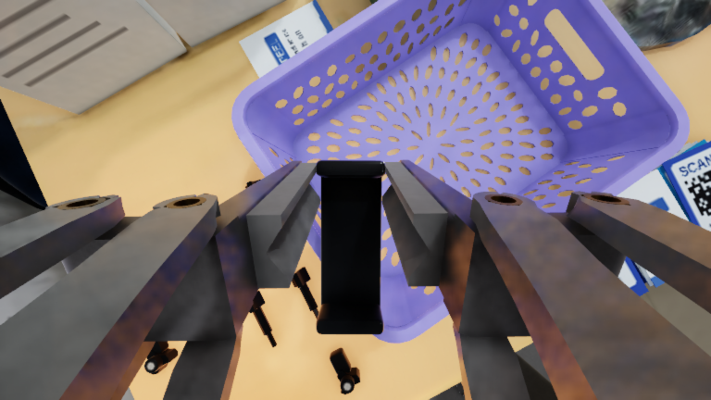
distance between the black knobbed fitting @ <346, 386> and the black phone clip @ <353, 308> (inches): 5
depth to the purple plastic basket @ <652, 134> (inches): 6
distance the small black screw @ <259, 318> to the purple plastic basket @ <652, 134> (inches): 12
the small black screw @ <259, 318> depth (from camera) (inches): 8
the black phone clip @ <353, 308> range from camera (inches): 5
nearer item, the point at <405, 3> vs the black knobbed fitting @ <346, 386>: point at <405, 3>
